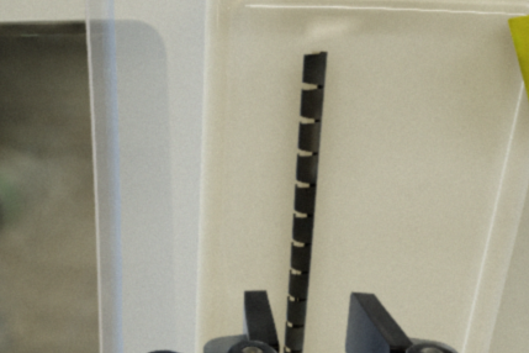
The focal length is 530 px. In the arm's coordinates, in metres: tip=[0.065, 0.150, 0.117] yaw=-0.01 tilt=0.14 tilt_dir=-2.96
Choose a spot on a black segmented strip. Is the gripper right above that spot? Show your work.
Black segmented strip: at (302, 199)
Spot straight below the gripper: (296, 224)
Error right in the image ~ 0.002 m
Error up in the image ~ 0.013 m
Image right, in the arm's axes = (cos(yaw), sin(yaw)) = (cos(-0.01), sin(-0.01)) = (1.000, -0.010)
Image up, in the arm's axes = (-sin(yaw), cos(yaw)) = (0.010, 1.000)
Move = error right * image right + error up * image up = 0.002 * (1.000, -0.010) + 0.013 * (0.010, 1.000) = (0.002, 0.013) m
New position = tip + move = (0.065, 0.150) + (0.002, 0.013) = (0.067, 0.163) m
Distance to move = sqrt(0.002**2 + 0.013**2) = 0.013 m
Lined up (within 0.02 m)? 0.013 < 0.02, so yes
